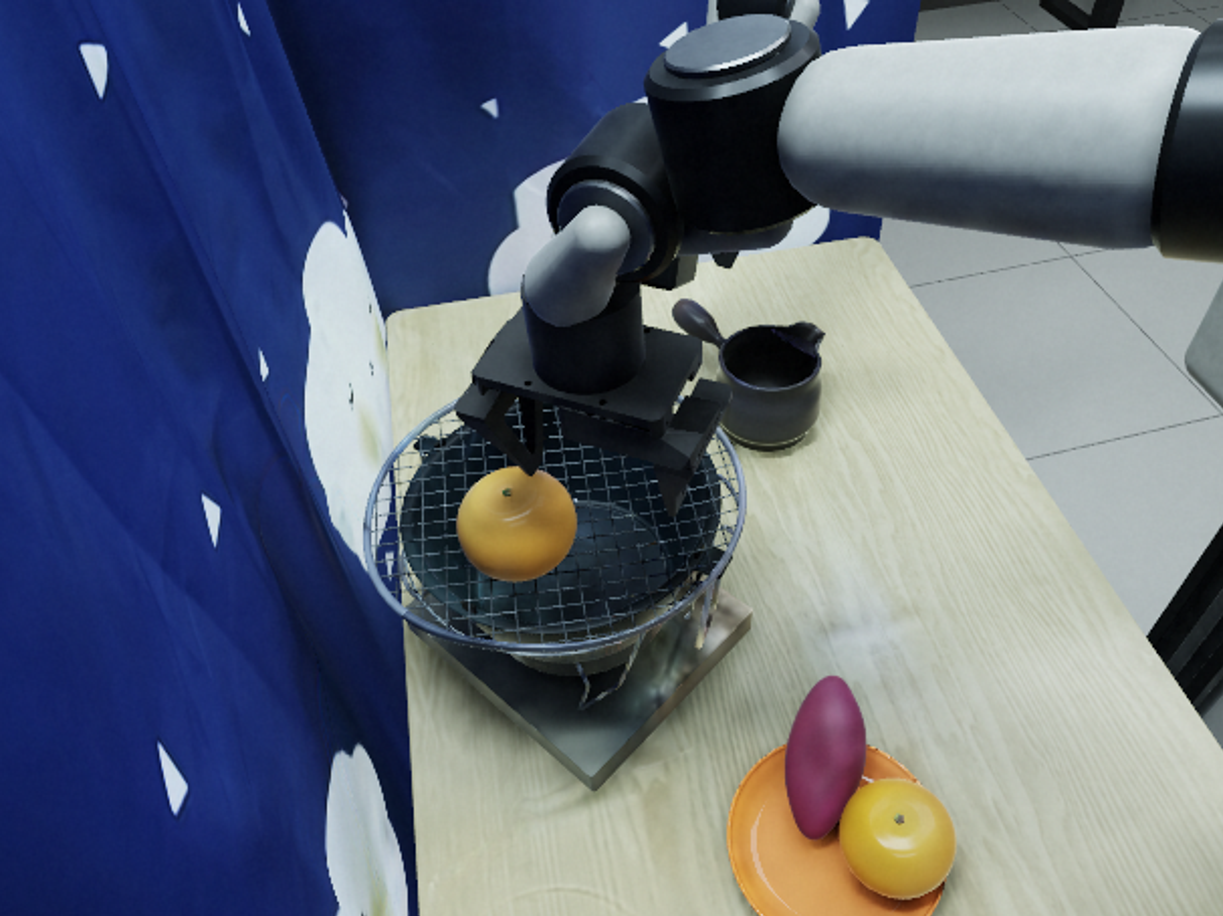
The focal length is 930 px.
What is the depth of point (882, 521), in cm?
85.2
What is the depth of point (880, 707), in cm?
72.8
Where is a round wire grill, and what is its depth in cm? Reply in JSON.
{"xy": [681, 606], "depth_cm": 57.4}
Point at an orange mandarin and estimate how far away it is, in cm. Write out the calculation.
Pixel: (899, 822)
Endpoints: (839, 839), (956, 839)
Apparent size = 956 − 839 = 117 px
Physical size ≈ 7.5 cm
Depth = focal length × physical size ÷ apparent size = 930 × 7.5 ÷ 117 = 59.6 cm
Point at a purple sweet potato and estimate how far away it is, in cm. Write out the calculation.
Pixel: (826, 733)
Endpoints: (825, 677), (825, 837)
Apparent size = 837 − 677 = 160 px
Physical size ≈ 10.8 cm
Depth = focal length × physical size ÷ apparent size = 930 × 10.8 ÷ 160 = 62.8 cm
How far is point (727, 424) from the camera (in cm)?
89.6
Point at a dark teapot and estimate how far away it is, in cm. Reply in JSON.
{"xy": [767, 402], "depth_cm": 85.7}
